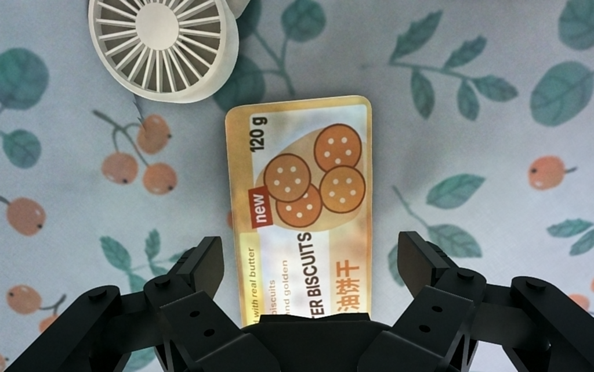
Question: If I'm looking through this camera, how far away is the yellow biscuit package at x=315, y=236?
Answer: About 6.3 inches

Question: If I'm looking through this camera, how far away is the point at x=352, y=240?
Answer: About 6.4 inches

Question: If I'm looking through this camera, how far away is the point at x=191, y=290?
Answer: About 3.8 inches

Question: If I'm looking through this camera, how far away is the point at x=165, y=279?
Answer: About 3.9 inches

